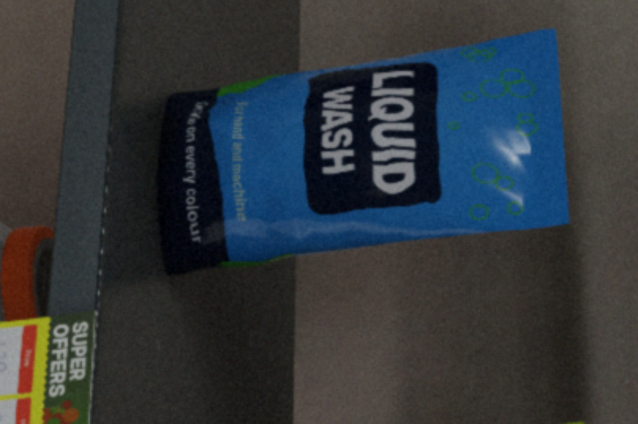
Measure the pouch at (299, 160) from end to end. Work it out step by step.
Actual size ≈ 24.1 cm
Endpoints: (156, 180), (562, 125)
Size in pixels = sqrt((562 - 156)^2 + (180 - 125)^2) = 410 px
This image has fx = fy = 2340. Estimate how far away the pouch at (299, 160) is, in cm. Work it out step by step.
Depth = focal length * actual size / size in pixels = 2340 * 24.1 / 410 = 137.5 cm
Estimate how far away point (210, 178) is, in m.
1.373
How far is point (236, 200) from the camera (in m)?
1.365
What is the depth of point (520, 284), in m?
2.133
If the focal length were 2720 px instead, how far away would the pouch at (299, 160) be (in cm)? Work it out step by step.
Depth = focal length * actual size / size in pixels = 2720 * 24.1 / 410 = 159.9 cm
